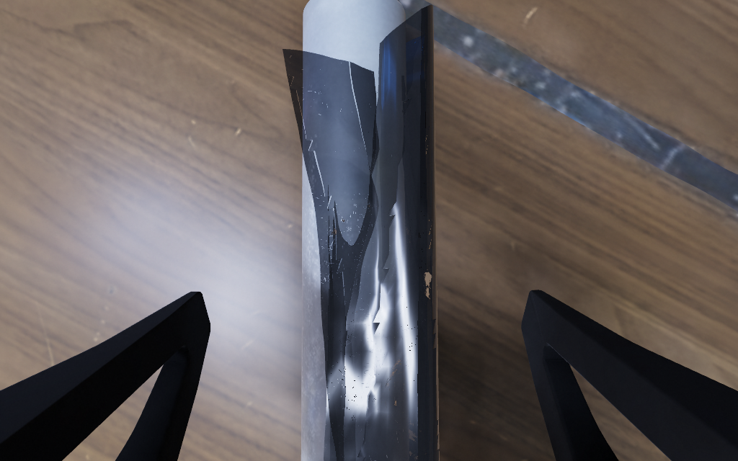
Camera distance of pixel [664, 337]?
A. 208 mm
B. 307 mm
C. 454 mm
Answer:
A.
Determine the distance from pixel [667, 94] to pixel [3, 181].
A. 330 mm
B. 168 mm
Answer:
A.
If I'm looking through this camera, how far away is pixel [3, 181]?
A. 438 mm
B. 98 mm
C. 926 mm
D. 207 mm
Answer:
D.
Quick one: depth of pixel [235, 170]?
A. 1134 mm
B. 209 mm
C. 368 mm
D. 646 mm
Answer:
B.
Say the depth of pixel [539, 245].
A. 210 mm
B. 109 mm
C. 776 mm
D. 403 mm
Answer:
A.
